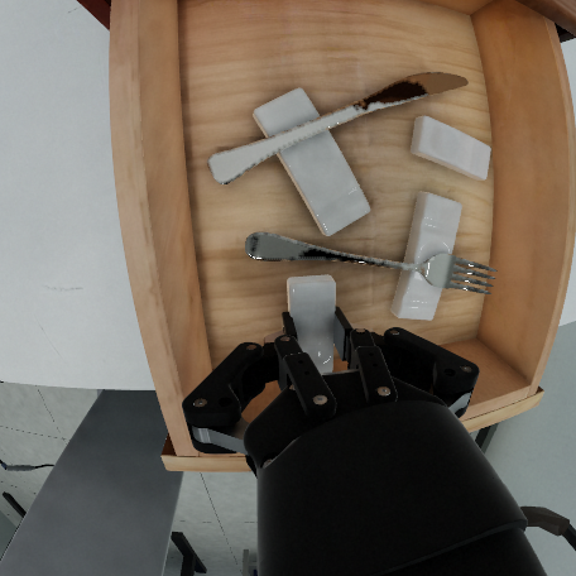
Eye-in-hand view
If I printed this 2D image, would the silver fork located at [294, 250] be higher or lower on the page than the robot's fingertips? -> In the 2D image, the silver fork located at [294, 250] appears higher than the robot's fingertips.
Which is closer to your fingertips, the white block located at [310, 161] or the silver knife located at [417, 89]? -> The white block is the nearer one.
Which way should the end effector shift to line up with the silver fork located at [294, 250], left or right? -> Left, as far as I can tell.
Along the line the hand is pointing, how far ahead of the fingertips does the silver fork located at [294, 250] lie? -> Around 0.9 inches forward.
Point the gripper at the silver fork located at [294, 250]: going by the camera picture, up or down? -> Camera frame says up.
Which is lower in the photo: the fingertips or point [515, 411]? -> Point [515, 411] is lower in the photo.
